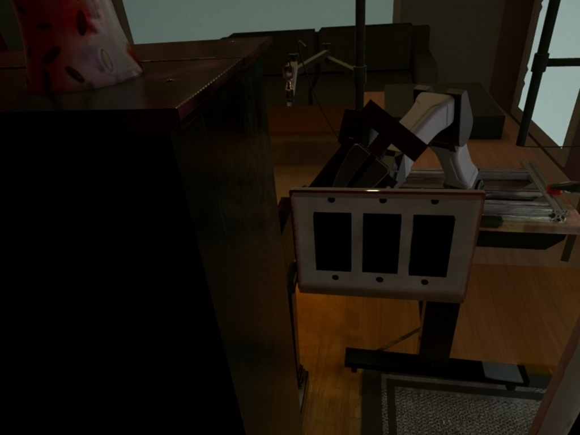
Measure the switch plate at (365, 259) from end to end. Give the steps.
Real size ≈ 17.4 cm
Edge pixels: (294, 242), (475, 246)
Size in the image = √((475 − 294)² + (246 − 242)²) = 181 px
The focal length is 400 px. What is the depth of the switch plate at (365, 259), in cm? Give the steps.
Depth = focal length × real size / size in the image = 400 × 17.4 / 181 = 38.5 cm
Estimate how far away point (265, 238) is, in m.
0.78
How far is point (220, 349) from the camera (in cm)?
58.2
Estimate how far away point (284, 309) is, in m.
0.97
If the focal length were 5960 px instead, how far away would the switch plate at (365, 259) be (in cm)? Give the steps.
Depth = focal length × real size / size in the image = 5960 × 17.4 / 181 = 573.0 cm
